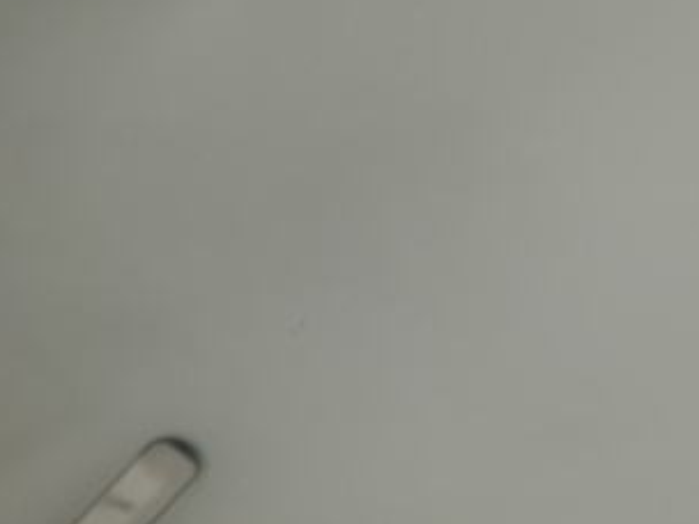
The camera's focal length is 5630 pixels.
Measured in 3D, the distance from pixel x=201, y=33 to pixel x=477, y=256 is 0.34 m.
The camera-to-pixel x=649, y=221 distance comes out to 5.11 m.
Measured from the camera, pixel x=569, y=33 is 5.23 m away.
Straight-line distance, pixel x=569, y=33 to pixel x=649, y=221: 0.22 m.
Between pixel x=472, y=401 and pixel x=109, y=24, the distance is 0.51 m.
